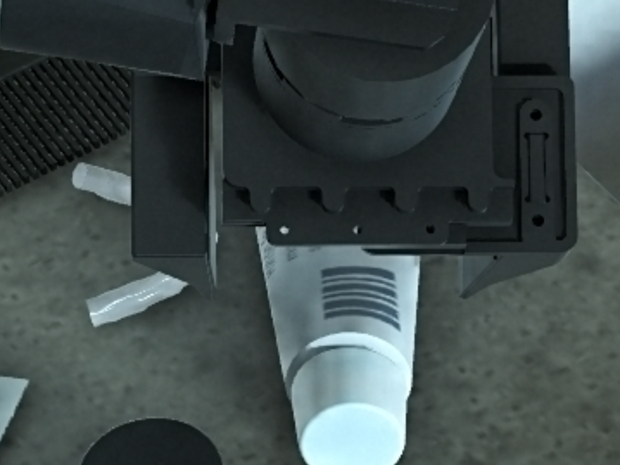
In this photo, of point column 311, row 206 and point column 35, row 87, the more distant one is point column 35, row 87.
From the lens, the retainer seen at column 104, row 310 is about 45 inches away.
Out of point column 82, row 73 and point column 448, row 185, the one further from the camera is point column 82, row 73.
